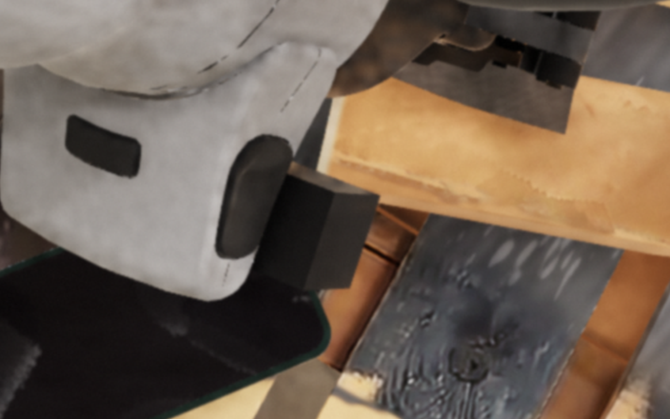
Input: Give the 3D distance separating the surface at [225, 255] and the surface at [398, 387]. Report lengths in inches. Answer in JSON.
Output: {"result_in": 10.8}
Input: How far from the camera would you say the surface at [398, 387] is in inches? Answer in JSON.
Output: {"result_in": 24.4}
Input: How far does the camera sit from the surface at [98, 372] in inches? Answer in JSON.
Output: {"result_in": 24.2}
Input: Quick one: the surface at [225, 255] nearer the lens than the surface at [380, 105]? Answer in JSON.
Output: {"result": true}
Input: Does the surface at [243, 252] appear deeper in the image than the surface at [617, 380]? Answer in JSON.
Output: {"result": false}
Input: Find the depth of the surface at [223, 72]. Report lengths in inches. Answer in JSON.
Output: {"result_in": 13.1}
